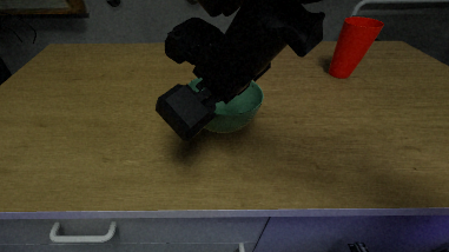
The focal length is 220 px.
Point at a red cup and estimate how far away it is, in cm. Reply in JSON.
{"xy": [362, 34], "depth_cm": 49.4}
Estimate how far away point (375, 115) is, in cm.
47.0
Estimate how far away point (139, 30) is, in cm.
105.9
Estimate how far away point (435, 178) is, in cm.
35.3
